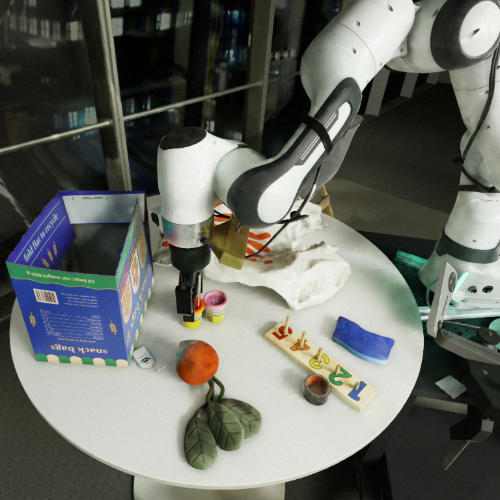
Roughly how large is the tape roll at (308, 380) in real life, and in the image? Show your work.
Real size ≈ 5.1 cm
Edges: (312, 404), (320, 375)
Size in pixels = √((320 − 312)² + (404 − 375)²) = 30 px
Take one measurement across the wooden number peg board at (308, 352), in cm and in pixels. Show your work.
Real size ≈ 21.7 cm
Edges: (275, 325), (368, 402)
Size in pixels = √((368 − 275)² + (402 − 325)²) = 121 px
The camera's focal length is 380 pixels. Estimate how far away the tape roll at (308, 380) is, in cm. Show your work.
Distance from the camera = focal length × real size ÷ size in pixels = 380 × 5.1 ÷ 30 = 64.6 cm
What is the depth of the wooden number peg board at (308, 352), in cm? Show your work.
Distance from the camera = focal length × real size ÷ size in pixels = 380 × 21.7 ÷ 121 = 68.1 cm
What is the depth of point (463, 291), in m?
0.898
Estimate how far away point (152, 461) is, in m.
0.564
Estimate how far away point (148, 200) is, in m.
1.196
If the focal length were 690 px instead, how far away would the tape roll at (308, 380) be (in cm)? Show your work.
Distance from the camera = focal length × real size ÷ size in pixels = 690 × 5.1 ÷ 30 = 117.3 cm
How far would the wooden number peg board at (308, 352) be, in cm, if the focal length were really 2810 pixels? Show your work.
Distance from the camera = focal length × real size ÷ size in pixels = 2810 × 21.7 ÷ 121 = 503.9 cm
